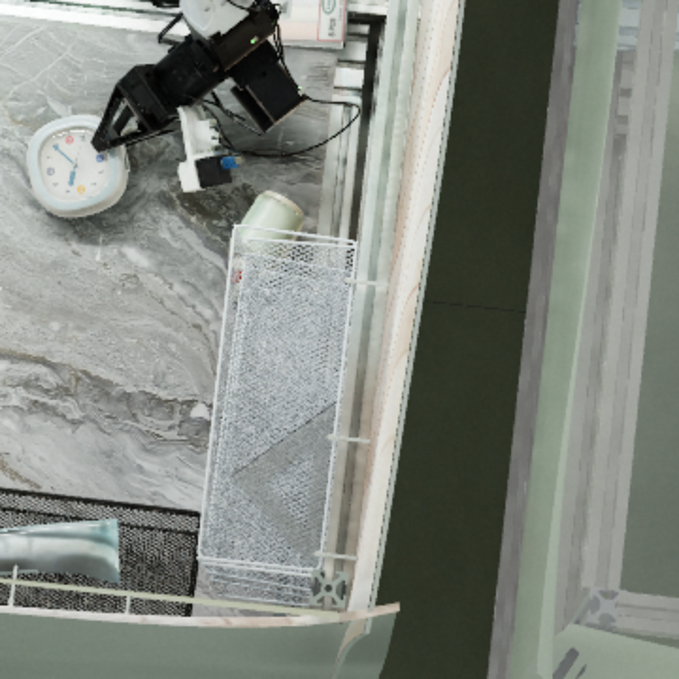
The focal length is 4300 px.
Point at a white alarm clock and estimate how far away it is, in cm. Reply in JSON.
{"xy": [66, 183], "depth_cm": 449.7}
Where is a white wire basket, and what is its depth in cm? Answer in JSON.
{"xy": [274, 419], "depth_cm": 410.9}
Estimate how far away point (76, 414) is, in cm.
450.3
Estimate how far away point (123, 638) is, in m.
3.723
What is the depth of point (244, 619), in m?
3.544
